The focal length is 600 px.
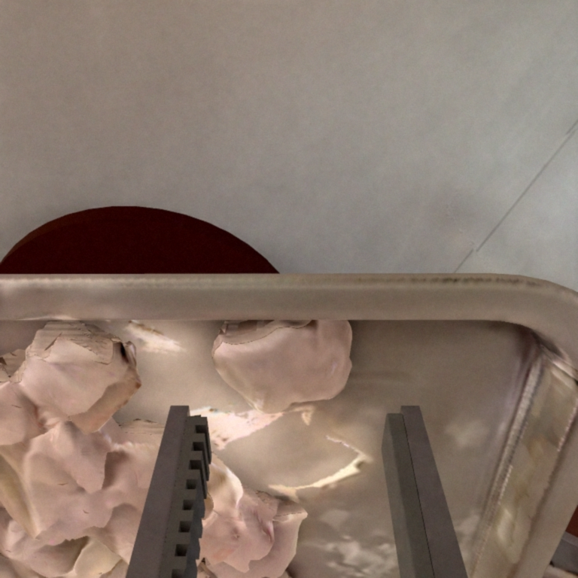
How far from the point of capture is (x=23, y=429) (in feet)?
0.463

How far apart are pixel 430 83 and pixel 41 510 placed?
0.825 meters

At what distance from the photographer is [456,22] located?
2.638 feet

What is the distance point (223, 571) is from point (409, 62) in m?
0.789

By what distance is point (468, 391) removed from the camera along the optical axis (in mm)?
157

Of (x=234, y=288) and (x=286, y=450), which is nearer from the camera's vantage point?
(x=234, y=288)

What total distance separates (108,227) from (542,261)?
28.73 inches

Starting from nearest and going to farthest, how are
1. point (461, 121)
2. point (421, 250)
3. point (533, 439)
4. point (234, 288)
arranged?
point (234, 288), point (533, 439), point (461, 121), point (421, 250)

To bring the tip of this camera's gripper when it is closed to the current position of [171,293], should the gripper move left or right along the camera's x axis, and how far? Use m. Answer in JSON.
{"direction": "left", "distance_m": 0.025}

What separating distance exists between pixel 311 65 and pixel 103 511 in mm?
774

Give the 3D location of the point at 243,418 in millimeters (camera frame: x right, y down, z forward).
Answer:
(-12, 35, 164)

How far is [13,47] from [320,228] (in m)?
0.519

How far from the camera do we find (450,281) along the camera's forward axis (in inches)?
4.71

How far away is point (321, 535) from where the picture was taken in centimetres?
19.9

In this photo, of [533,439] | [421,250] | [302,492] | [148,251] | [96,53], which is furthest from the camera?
[421,250]

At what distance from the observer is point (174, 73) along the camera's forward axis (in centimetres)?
84.5

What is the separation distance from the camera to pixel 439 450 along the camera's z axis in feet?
0.564

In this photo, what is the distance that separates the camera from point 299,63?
2.745ft

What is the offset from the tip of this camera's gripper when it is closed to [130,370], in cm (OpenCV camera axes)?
(-3.6, -1.0, 1.3)

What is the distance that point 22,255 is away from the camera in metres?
0.979

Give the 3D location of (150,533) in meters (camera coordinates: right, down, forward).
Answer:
(-0.022, 0.039, 0.096)

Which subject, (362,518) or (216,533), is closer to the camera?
(216,533)

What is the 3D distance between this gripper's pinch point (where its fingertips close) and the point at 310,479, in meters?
0.067

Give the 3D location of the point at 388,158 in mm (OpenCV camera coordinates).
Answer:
(153, -201, 923)

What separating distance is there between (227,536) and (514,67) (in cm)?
83.9

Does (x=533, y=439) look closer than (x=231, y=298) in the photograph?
No

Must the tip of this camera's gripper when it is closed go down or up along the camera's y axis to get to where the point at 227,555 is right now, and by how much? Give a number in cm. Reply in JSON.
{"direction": "down", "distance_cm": 4.6}
